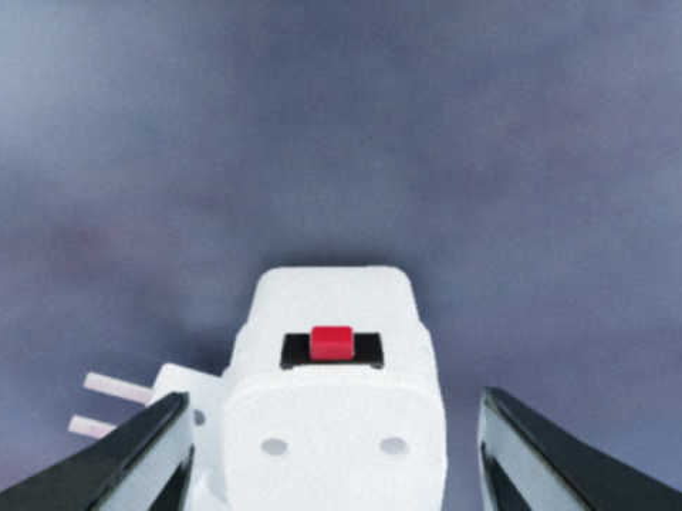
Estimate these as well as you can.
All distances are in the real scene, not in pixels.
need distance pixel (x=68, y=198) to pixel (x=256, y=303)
Roughly 4.7 cm

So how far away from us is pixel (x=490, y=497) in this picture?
Roughly 13.4 cm

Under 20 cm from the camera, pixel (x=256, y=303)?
Yes

